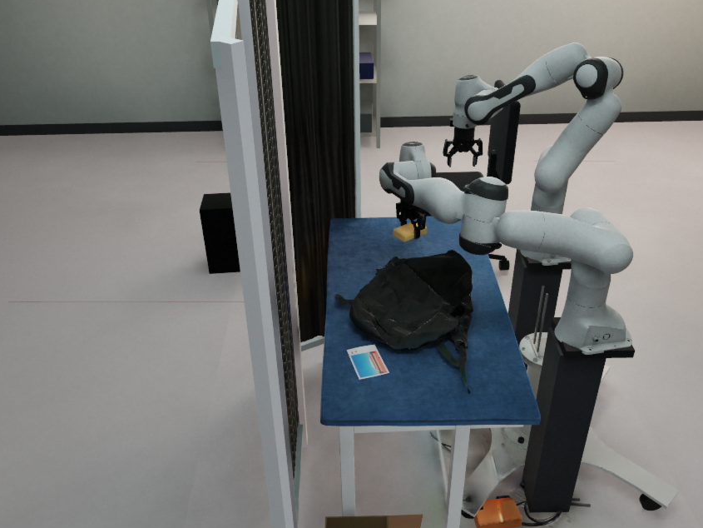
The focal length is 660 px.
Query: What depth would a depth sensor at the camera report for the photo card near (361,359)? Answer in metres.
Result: 1.95 metres
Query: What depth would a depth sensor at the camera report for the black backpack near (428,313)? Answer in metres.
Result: 2.06 metres
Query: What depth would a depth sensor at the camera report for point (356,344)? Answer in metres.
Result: 2.02 metres
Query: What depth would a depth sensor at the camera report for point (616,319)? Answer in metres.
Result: 1.93 metres
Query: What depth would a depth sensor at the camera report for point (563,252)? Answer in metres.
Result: 1.78 metres
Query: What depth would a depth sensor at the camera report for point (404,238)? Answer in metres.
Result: 2.32 metres
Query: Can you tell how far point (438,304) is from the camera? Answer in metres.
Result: 2.07 metres
